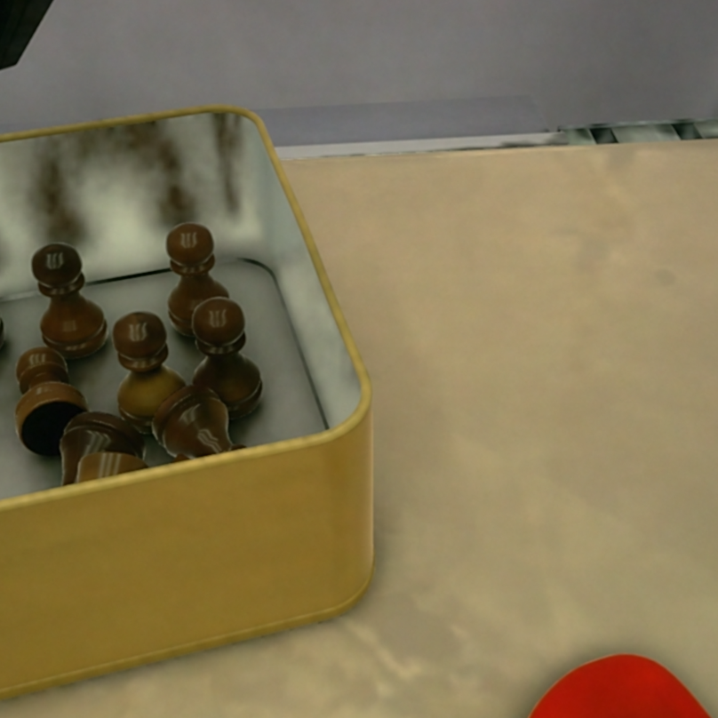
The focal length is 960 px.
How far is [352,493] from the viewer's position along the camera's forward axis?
16.5 cm

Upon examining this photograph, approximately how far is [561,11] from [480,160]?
0.09 meters

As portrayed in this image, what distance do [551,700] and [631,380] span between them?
0.10m

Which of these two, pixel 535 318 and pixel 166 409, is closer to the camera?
pixel 166 409

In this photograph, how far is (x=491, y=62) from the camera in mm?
370

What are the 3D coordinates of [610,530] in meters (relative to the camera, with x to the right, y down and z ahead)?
(0.053, 0.036, 0.202)

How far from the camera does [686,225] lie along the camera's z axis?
0.28m

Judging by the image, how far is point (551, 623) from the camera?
0.19 m

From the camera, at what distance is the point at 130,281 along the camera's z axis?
0.26 m

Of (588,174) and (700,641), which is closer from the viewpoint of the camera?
(700,641)

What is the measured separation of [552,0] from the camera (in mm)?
355

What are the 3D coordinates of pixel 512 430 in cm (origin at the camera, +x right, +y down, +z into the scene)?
(3.6, 1.7, 22.3)

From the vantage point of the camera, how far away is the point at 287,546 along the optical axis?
16.7cm

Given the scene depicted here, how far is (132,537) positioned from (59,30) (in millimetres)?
254

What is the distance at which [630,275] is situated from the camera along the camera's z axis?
265 millimetres

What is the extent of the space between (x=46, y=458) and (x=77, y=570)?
0.06m

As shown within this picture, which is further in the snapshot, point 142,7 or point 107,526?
point 142,7
